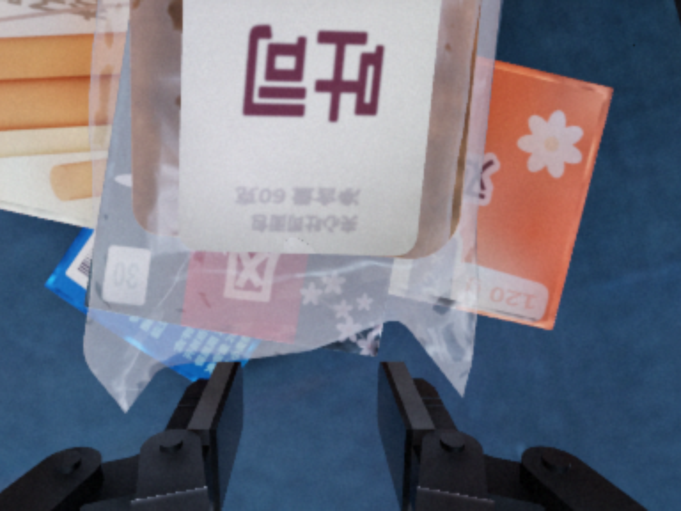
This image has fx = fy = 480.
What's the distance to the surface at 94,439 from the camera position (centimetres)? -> 26.6 cm
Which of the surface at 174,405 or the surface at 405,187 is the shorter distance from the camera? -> The surface at 405,187
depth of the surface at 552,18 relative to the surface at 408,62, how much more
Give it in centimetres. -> 18.5 cm
